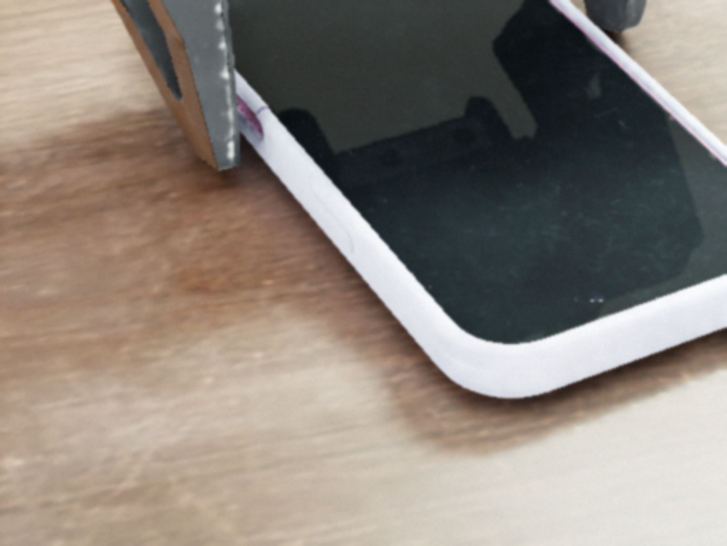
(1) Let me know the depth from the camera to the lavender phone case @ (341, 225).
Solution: approximately 502 millimetres
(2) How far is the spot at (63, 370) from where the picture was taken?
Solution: approximately 488 millimetres
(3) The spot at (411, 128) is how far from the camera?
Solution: approximately 522 millimetres
